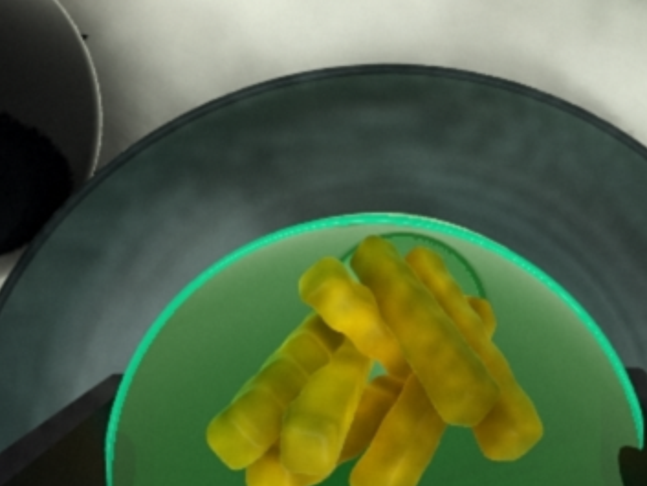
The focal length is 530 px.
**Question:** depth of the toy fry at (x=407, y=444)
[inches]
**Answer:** ~4.7 inches.

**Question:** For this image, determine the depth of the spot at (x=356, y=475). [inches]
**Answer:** ~4.7 inches.

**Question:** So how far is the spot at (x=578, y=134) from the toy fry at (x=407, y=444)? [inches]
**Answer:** ~3.9 inches.

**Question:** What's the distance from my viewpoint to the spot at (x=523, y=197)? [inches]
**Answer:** ~6.7 inches.

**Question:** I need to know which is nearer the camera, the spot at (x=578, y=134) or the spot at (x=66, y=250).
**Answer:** The spot at (x=578, y=134).

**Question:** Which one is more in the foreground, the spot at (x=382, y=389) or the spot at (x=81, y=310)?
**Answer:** The spot at (x=382, y=389).

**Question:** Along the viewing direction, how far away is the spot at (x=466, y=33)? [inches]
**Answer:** ~6.7 inches.

